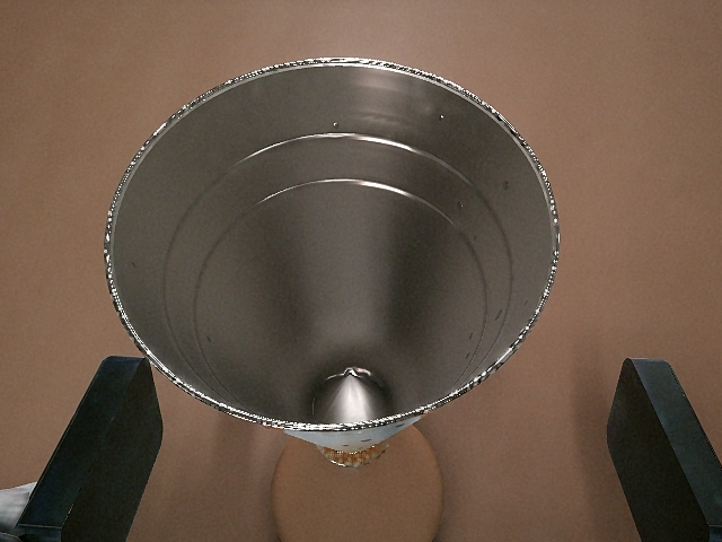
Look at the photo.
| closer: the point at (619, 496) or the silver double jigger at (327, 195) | the silver double jigger at (327, 195) |
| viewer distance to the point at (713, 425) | 7.0 in |
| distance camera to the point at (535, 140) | 9.1 in |
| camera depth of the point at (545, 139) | 9.1 in |
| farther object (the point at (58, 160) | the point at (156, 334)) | the point at (58, 160) |
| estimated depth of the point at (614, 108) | 9.4 in |
